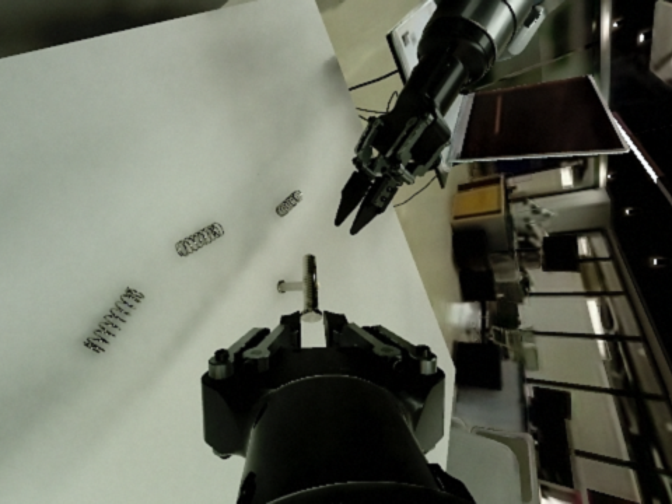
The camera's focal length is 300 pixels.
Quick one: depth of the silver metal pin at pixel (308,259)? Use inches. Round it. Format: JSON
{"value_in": 10}

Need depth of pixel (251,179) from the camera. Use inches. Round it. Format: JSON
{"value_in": 14}

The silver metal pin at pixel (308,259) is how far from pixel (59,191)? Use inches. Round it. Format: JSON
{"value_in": 8}

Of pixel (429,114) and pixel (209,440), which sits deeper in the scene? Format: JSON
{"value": "pixel (429,114)"}

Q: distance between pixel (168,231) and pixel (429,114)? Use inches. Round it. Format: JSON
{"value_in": 10}

